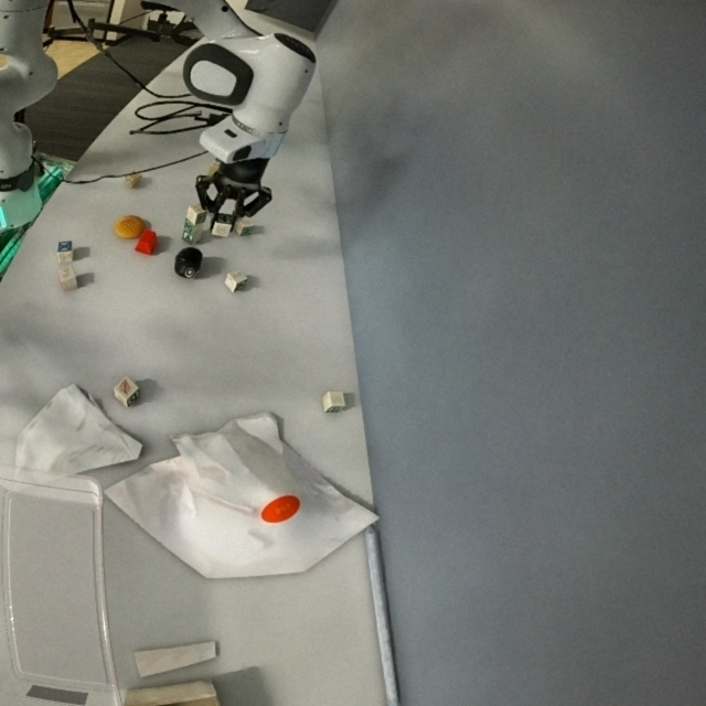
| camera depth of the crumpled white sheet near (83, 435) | 446 mm. |
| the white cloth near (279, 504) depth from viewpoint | 480 mm. |
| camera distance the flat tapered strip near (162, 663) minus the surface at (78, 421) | -118 mm. |
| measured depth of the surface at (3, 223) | 549 mm. |
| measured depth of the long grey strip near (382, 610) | 512 mm. |
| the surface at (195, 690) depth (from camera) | 310 mm. |
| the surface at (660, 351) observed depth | 253 mm. |
